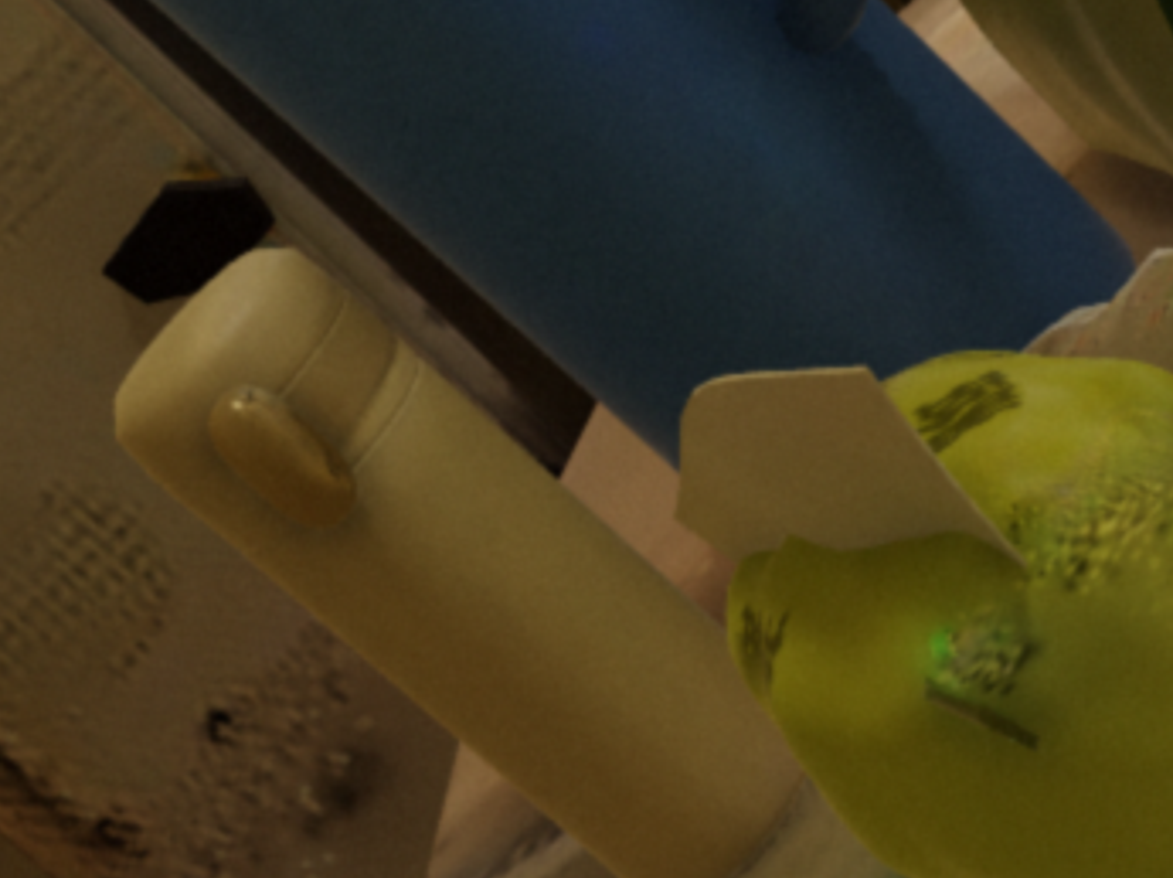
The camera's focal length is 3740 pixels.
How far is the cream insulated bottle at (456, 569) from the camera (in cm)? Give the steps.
Physical size ≈ 19.4 cm
Endpoints: (176, 316), (759, 843)
Size in pixels = sqrt((759 - 176)^2 + (843 - 316)^2) = 786 px
Distance = focal length * physical size / size in pixels = 3740 * 19.4 / 786 = 92.3 cm
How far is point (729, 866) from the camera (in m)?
0.93
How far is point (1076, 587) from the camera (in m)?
0.73
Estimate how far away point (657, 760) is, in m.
0.92
